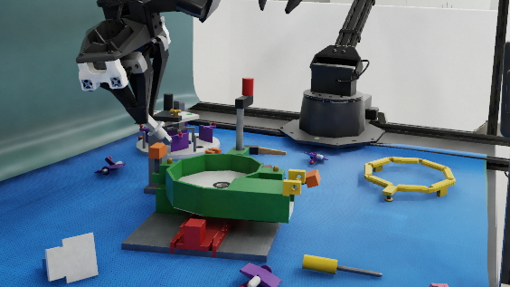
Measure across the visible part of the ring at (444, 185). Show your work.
Real span ≈ 13.6 cm
Edges: (369, 181), (452, 173)
Span in the image = √((452 - 369)² + (181 - 173)²) = 83 px
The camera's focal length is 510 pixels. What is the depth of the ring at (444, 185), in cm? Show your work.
Distance from the camera = focal length × real span / span in the image = 510 × 13.6 / 83 = 83.6 cm
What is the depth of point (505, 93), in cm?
47.3
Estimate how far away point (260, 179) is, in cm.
61.5
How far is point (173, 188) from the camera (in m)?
0.601
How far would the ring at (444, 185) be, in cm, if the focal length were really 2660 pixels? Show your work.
Distance from the camera = focal length × real span / span in the image = 2660 × 13.6 / 83 = 435.9 cm
